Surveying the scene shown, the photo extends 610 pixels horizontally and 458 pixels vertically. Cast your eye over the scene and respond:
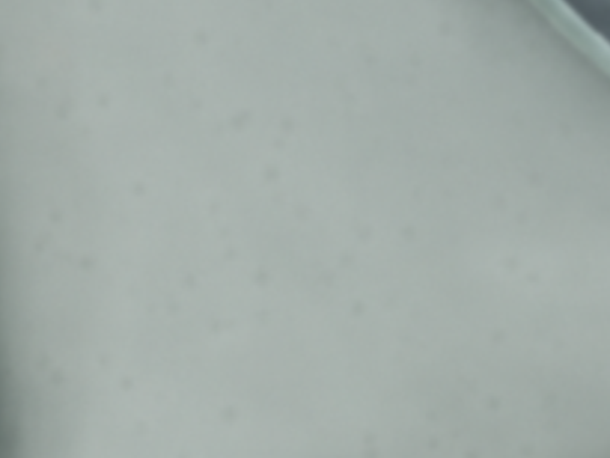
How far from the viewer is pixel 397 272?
0.677 feet

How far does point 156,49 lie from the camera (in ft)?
0.651

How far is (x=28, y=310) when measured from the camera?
206mm

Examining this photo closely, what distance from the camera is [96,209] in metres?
0.203

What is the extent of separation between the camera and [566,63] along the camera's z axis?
0.201 m

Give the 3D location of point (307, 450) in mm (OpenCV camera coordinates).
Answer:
(0, 36, 211)

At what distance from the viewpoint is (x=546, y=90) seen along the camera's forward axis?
7.94 inches

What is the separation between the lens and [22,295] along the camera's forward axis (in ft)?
0.673

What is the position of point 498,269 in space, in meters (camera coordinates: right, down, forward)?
(0.031, 0.006, 0.207)

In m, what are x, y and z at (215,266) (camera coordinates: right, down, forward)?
(-0.015, 0.006, 0.205)

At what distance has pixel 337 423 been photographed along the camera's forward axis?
0.211 metres

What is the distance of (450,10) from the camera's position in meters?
0.199
